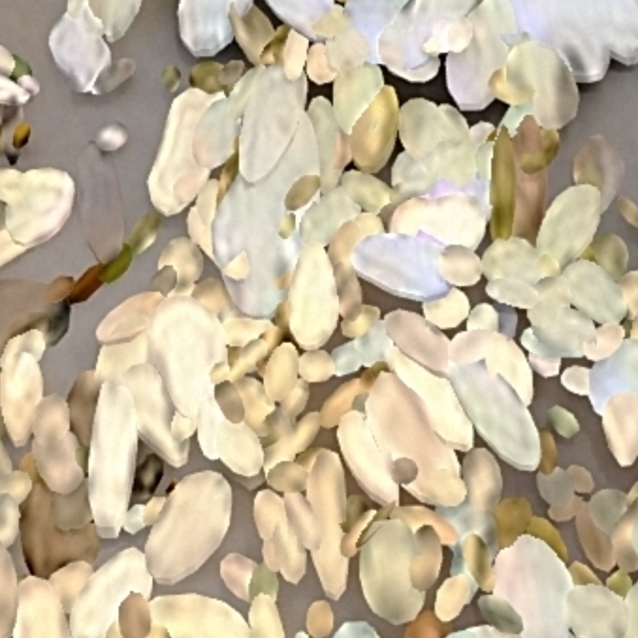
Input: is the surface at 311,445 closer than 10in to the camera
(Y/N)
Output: N
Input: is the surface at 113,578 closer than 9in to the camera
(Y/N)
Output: N
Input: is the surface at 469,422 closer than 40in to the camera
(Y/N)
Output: Y
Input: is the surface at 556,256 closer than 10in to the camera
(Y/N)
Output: N
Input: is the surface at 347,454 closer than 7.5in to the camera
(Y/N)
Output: N
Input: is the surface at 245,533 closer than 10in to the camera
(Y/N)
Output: N
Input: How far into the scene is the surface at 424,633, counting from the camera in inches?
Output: 18.1in
